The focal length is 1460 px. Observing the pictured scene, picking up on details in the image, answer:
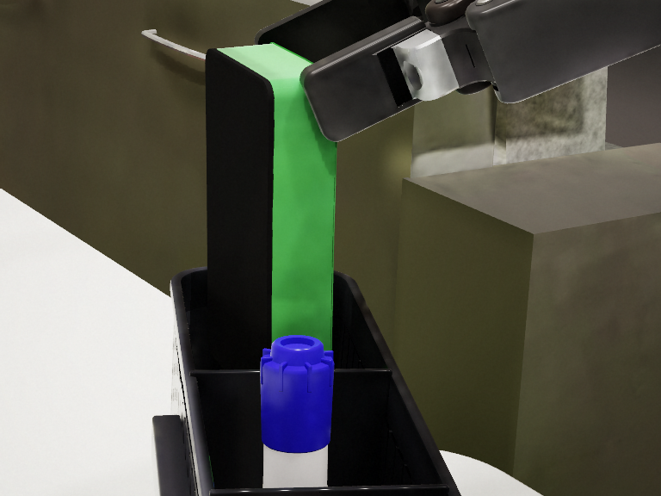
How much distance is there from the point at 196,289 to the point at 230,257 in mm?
58

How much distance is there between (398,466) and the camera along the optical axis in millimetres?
403

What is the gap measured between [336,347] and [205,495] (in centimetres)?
16.5

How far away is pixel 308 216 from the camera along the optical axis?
41.7 cm

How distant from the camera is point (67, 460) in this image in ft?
2.01

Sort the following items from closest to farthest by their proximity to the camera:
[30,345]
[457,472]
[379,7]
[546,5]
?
[546,5]
[379,7]
[457,472]
[30,345]

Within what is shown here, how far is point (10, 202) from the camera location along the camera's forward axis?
973 millimetres

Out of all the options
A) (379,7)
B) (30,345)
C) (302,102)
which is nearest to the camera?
(302,102)

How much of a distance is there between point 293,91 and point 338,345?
0.422 feet

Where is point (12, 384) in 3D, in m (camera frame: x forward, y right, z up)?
(0.685, -0.149, -0.064)

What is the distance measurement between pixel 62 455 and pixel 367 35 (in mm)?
253

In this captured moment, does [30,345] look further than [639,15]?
Yes

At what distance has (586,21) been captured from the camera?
0.38 m

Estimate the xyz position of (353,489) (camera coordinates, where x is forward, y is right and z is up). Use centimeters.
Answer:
(35.0, 0.5, -5.8)

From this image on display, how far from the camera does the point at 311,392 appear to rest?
0.38 meters

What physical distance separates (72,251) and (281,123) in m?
0.50

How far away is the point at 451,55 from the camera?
1.290 feet

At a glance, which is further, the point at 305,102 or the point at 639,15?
the point at 305,102

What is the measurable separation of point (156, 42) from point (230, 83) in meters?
1.47

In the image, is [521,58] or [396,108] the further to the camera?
[396,108]

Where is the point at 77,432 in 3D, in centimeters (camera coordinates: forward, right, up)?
(63.8, -11.0, -8.1)

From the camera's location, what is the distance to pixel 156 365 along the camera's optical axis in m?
0.71

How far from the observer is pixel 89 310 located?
78.4cm
